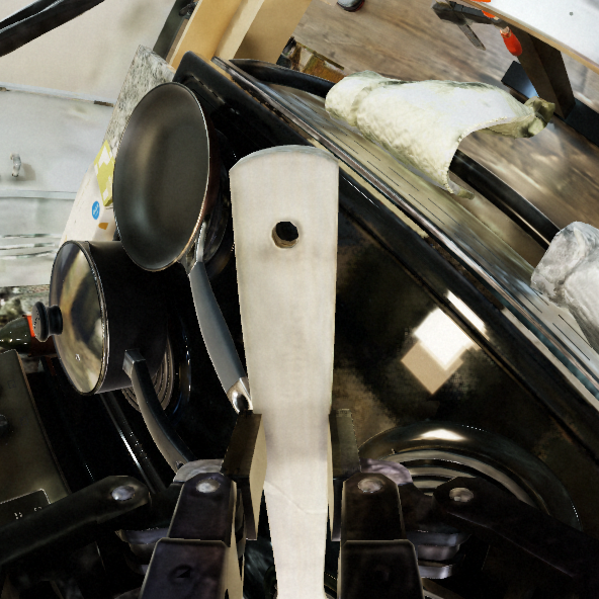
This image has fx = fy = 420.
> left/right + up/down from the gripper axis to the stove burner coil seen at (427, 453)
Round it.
right: 10 centimeters; down: 11 centimeters
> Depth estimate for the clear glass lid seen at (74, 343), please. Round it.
45 centimeters
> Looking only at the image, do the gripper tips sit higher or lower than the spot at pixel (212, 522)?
higher
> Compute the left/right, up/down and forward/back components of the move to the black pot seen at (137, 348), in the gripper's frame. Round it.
left: 19 centimeters; down: 9 centimeters; forward: 33 centimeters
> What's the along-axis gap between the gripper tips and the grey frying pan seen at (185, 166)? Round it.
36 centimeters
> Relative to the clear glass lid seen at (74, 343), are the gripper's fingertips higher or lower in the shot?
lower
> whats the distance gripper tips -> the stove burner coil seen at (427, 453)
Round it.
22 centimeters
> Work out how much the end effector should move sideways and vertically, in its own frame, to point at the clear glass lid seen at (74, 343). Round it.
left: 28 centimeters; down: 8 centimeters
